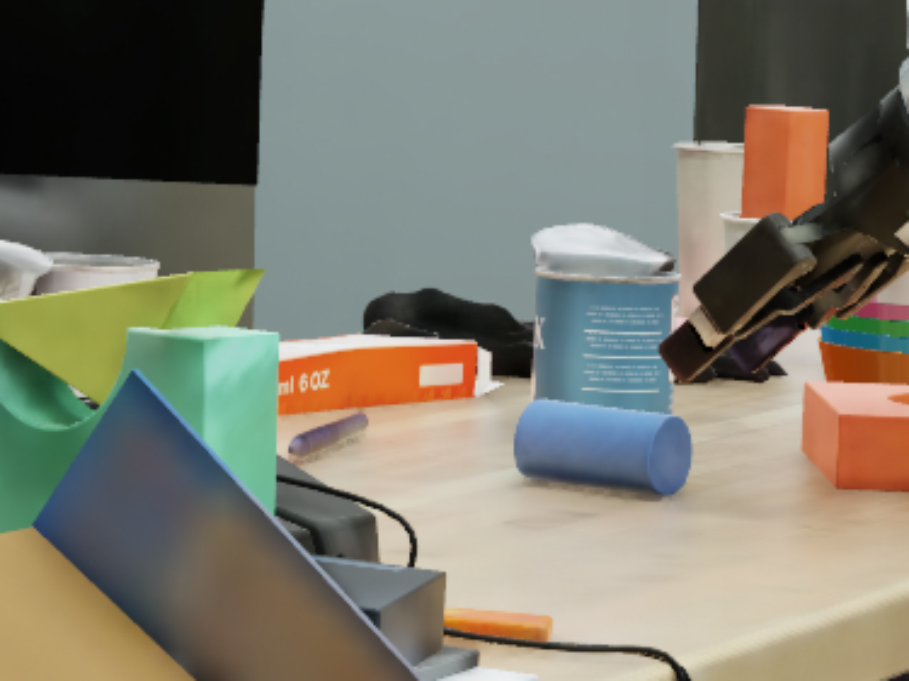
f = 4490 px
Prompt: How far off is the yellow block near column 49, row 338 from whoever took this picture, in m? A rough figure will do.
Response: Approx. 1.5 meters

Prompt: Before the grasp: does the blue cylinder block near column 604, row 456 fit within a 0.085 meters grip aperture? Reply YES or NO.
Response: YES

